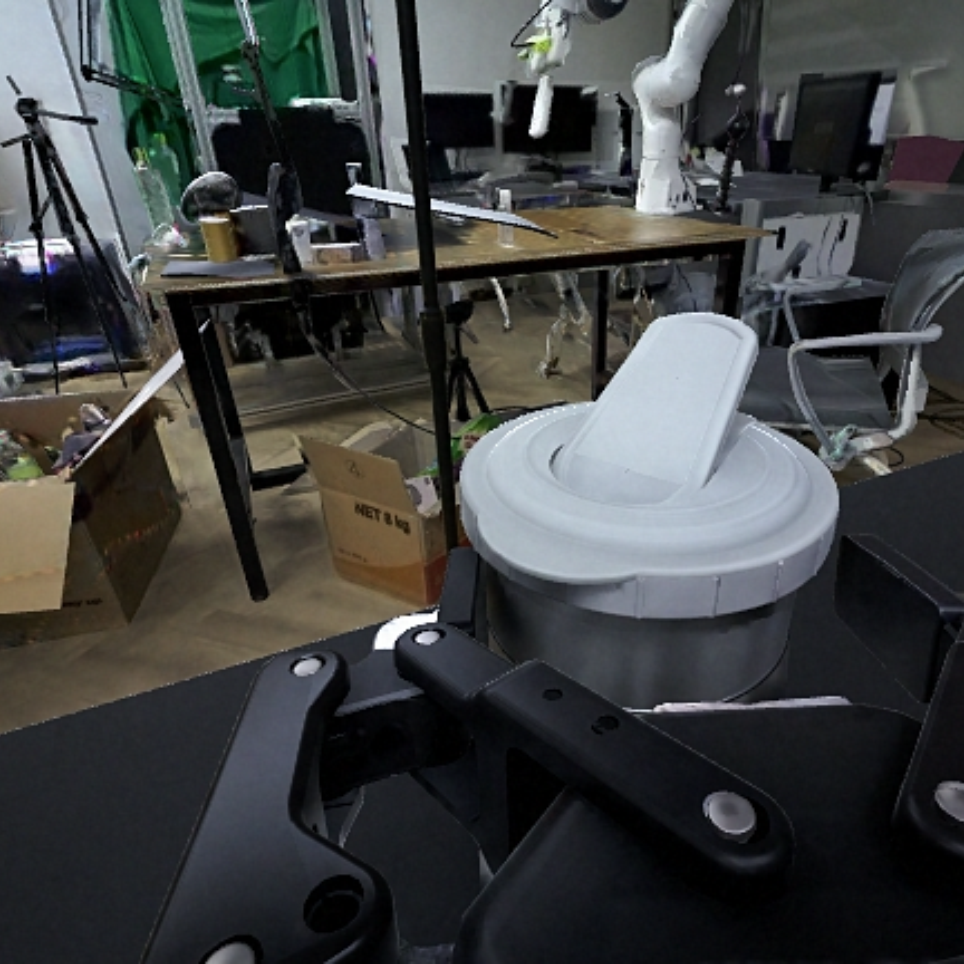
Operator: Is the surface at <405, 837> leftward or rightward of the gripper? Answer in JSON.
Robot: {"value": "left"}
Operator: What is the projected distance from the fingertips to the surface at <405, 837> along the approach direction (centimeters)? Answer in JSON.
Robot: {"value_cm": 9.4}
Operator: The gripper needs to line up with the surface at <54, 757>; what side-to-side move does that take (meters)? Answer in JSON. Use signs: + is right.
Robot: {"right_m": -0.294}
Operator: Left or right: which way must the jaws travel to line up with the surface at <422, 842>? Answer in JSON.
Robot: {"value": "left"}
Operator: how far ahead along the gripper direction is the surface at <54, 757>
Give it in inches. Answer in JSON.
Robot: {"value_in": 6.0}
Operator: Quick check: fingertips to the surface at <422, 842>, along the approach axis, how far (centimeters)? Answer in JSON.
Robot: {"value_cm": 9.1}
